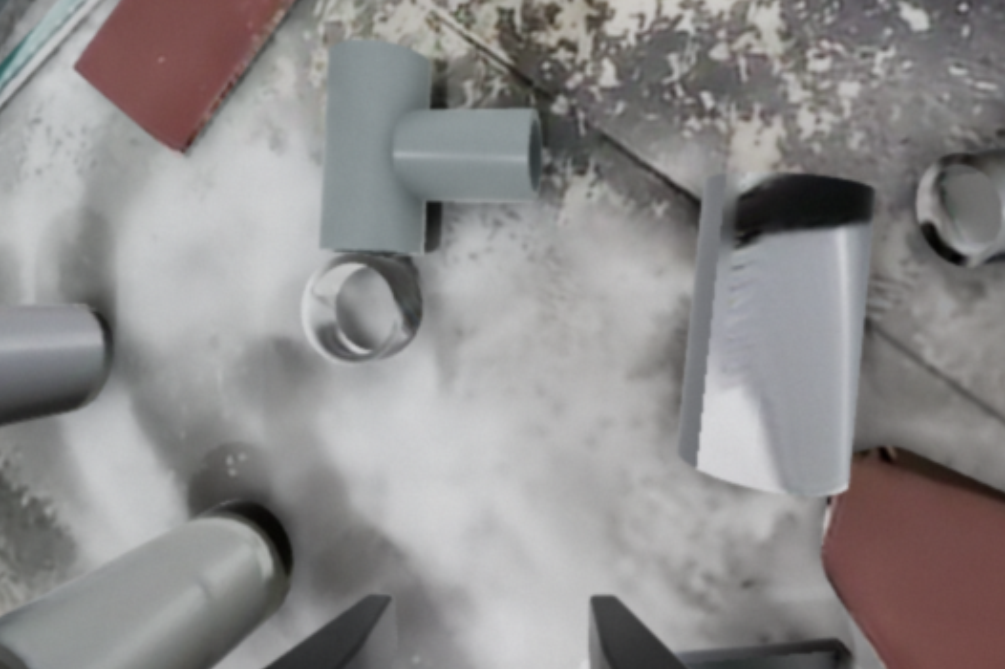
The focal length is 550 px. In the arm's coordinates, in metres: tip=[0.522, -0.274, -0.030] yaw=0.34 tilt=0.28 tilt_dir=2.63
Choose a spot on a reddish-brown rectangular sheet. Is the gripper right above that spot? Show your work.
Reddish-brown rectangular sheet: pixel (186, 41)
Going straight down, the gripper lands at: (550, 488)
Offset right in the picture ≈ -0.106 m
Offset up in the picture ≈ 0.122 m
Picture right, in the arm's axes = (cos(yaw), sin(yaw)) = (cos(0.34), sin(0.34)) = (0.943, 0.333)
Picture up, in the arm's axes = (-sin(yaw), cos(yaw)) = (-0.333, 0.943)
Move = offset right · picture right + offset up · picture up = -0.106 · (0.943, 0.333) + 0.122 · (-0.333, 0.943) = (-0.141, 0.080) m
Goal = tip + move = (0.522, -0.274) + (-0.141, 0.080) = (0.381, -0.194) m
Distance to move = √((-0.141)² + 0.080²) = 0.162 m
Lined up (within 0.02 m)? 0.162 ≥ 0.02, so no
